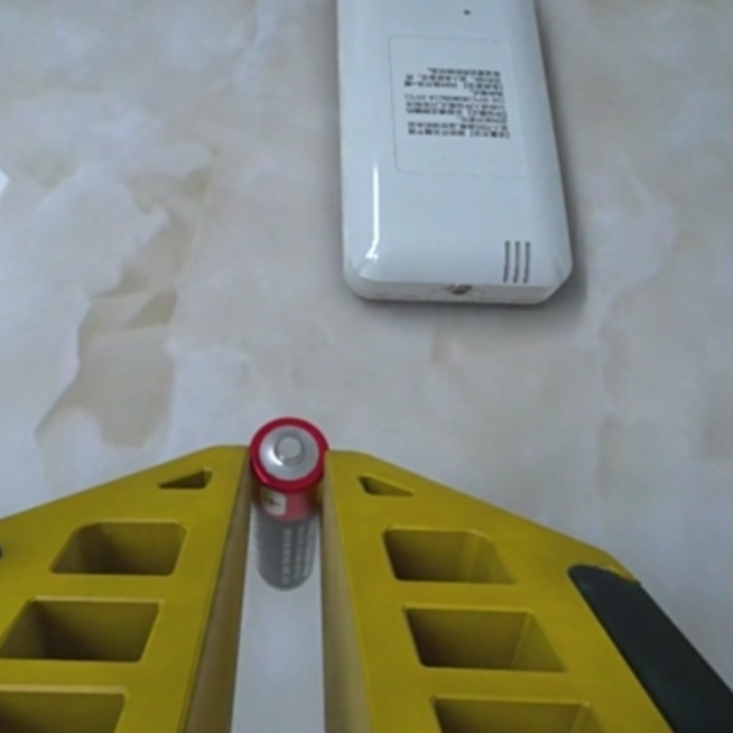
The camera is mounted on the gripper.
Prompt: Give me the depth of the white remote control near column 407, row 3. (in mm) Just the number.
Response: 191

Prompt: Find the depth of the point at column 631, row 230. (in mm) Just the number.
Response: 204

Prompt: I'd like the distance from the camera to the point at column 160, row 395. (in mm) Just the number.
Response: 170

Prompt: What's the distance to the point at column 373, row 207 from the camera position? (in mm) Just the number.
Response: 173

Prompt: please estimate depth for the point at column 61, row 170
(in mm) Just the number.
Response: 182

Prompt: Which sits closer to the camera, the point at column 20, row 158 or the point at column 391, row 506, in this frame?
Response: point at column 391, row 506

